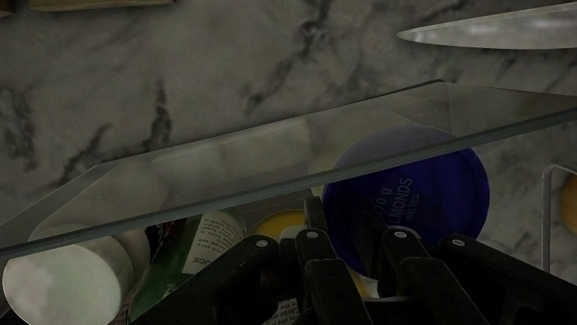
**distance from camera to the white pointed sheet seen at (560, 34)? Measure in centimetres. Return JSON.**
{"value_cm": 13}

**distance from camera to the surface at (551, 50)? Measure in centimetres. Return JSON.**
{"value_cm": 23}

**distance from camera to the surface at (89, 249)? Measure in centimetres. Return JSON.**
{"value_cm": 14}

**distance from camera to the surface at (431, 205)? Measure in centimetres. Return JSON.**
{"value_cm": 18}

**distance from camera to the surface at (270, 75)? Measure in centimetres. Return JSON.**
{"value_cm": 22}

**distance from camera to the surface at (32, 68)? Measure in centimetres. Return JSON.**
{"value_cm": 21}

